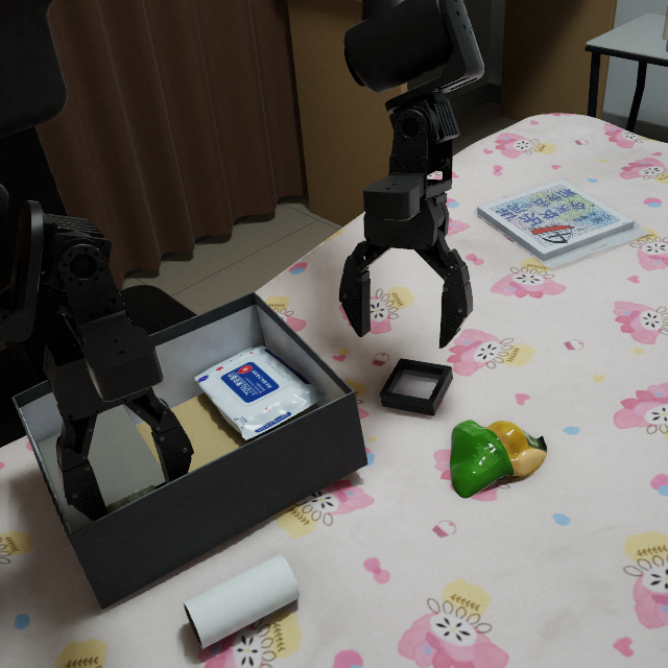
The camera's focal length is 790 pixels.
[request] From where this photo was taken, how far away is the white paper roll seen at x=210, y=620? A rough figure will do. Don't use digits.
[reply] sixty-nine centimetres
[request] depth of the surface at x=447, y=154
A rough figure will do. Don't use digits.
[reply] eighty-eight centimetres
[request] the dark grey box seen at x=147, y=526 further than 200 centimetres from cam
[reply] no
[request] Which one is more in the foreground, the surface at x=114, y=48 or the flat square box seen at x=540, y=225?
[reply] the flat square box seen at x=540, y=225
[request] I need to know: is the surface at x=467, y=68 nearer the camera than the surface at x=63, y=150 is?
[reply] yes
